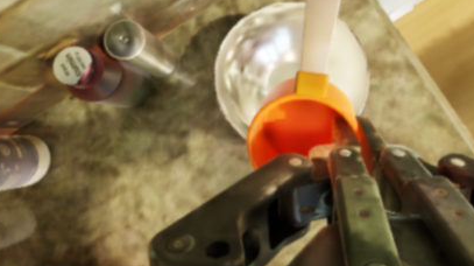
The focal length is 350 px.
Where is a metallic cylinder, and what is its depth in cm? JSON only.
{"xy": [134, 41], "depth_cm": 25.7}
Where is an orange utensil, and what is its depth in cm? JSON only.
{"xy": [302, 120], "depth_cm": 18.4}
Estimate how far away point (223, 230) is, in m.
0.087
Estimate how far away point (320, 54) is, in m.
0.147
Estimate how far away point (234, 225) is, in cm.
8.9
